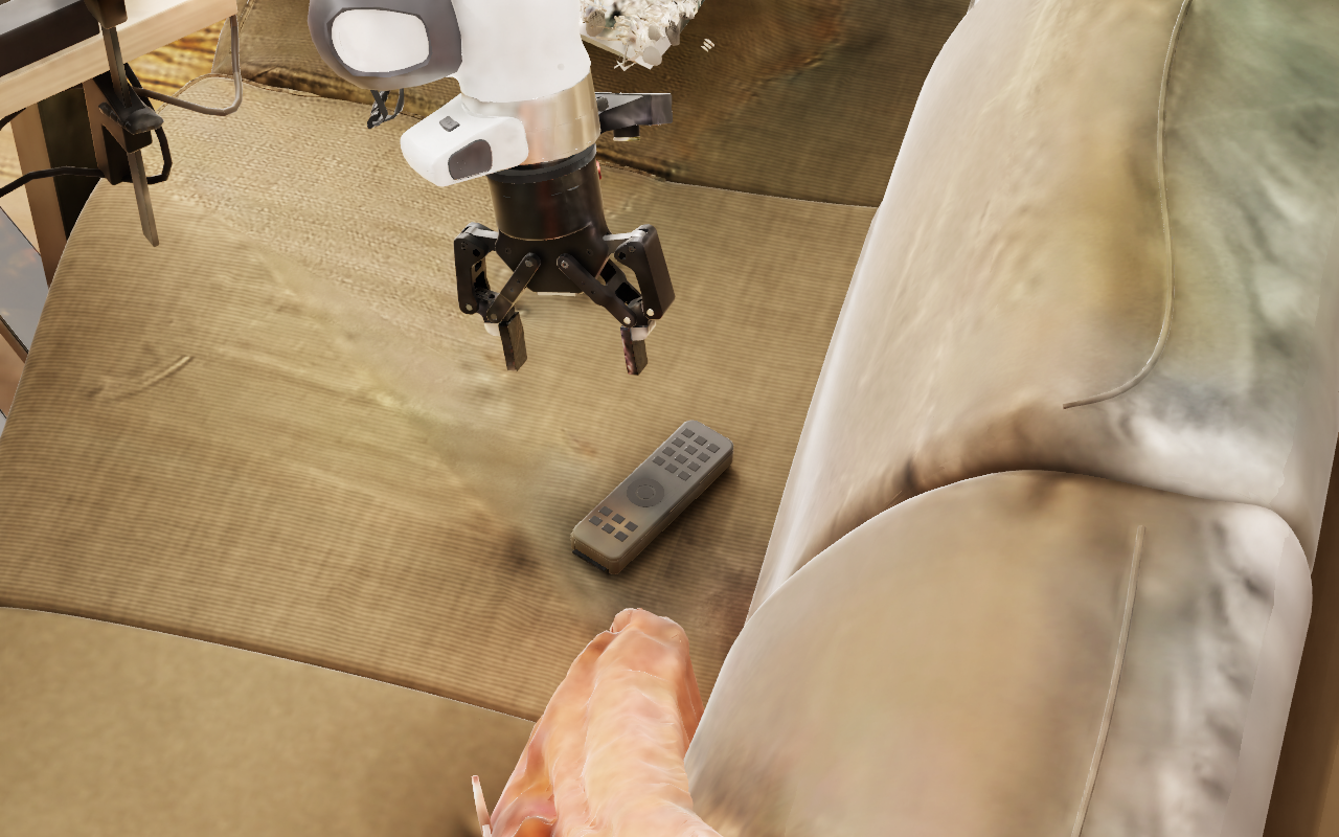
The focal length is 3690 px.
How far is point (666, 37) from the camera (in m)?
2.75
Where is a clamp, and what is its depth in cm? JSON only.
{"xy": [123, 149], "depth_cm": 259.5}
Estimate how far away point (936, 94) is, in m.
2.48
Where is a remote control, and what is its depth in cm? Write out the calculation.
Pixel: (625, 511)
Edge pixels: (629, 474), (673, 519)
Size in the image = sqrt((673 - 629)**2 + (519 - 474)**2) = 63 px
Real size ~ 4.5 cm
Distance = focal length * real size / size in the image = 3690 * 4.5 / 63 = 263.6 cm
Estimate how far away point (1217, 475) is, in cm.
204.4
